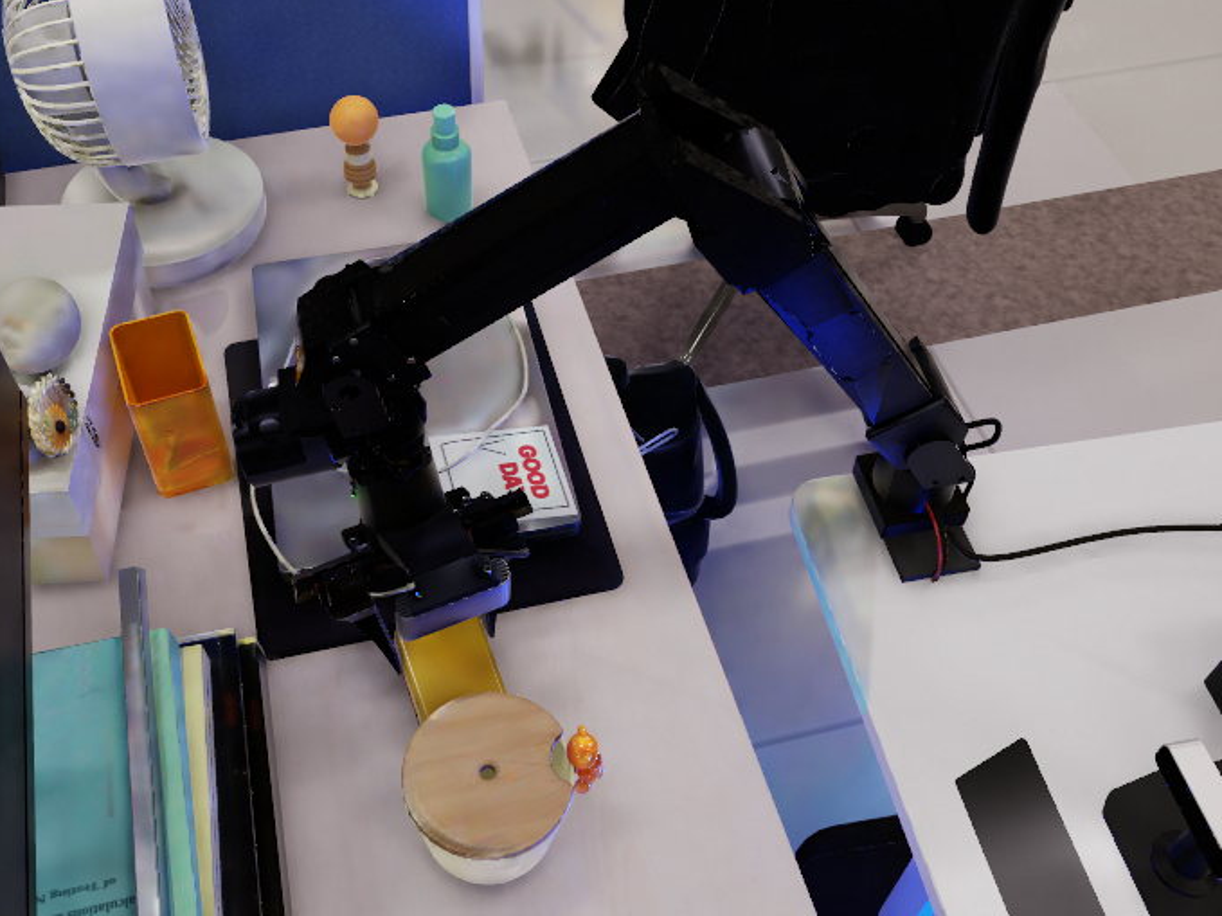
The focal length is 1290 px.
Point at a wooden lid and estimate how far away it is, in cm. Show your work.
Pixel: (447, 767)
Opposite edges: (470, 694), (501, 859)
Apparent size = sqrt((501 - 470)^2 + (859 - 694)^2) = 168 px
True size: about 10.5 cm
Distance = focal length * true size / apparent size = 1290 * 10.5 / 168 = 80.6 cm
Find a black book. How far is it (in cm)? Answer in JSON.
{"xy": [234, 898], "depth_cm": 76.7}
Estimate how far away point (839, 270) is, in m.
0.766
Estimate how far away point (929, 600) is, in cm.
95.4
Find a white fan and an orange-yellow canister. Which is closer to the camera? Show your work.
White fan: at (204, 202), depth: about 117.8 cm
Orange-yellow canister: at (186, 398), depth: about 93.8 cm
Comparison: 93.8 < 117.8
Closer: orange-yellow canister
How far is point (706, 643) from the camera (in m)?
0.933
